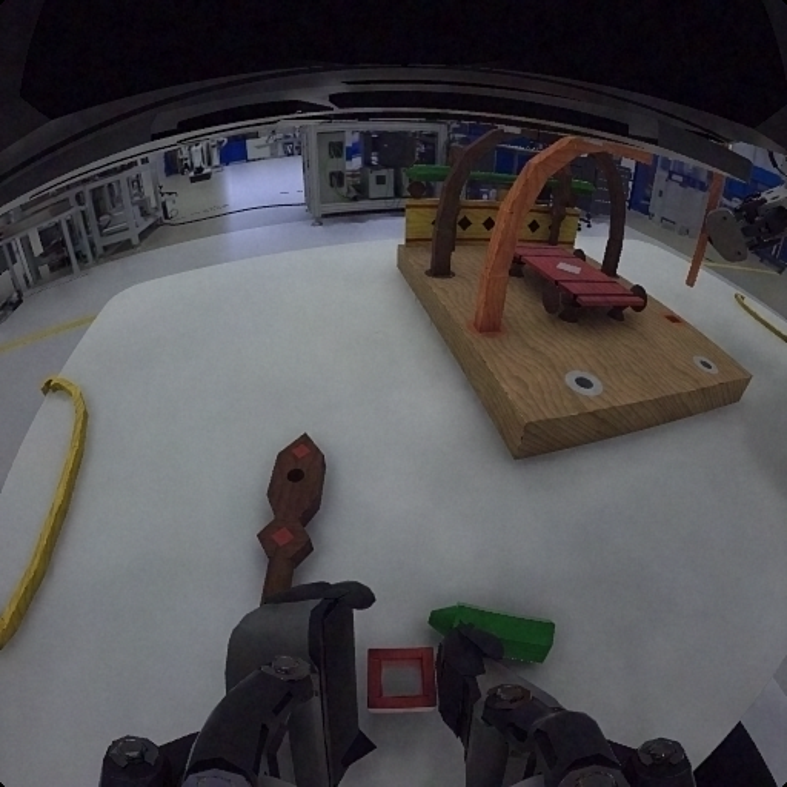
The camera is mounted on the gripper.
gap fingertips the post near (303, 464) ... 10 cm
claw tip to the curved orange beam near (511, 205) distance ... 22 cm
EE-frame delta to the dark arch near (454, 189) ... Right 5 cm, up 27 cm and forward 14 cm
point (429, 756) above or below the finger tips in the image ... Below
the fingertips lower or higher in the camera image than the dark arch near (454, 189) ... Lower
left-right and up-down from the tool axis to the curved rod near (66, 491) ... Left 19 cm and up 3 cm
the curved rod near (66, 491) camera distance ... 16 cm
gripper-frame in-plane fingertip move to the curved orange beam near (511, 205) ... Right 7 cm and up 20 cm
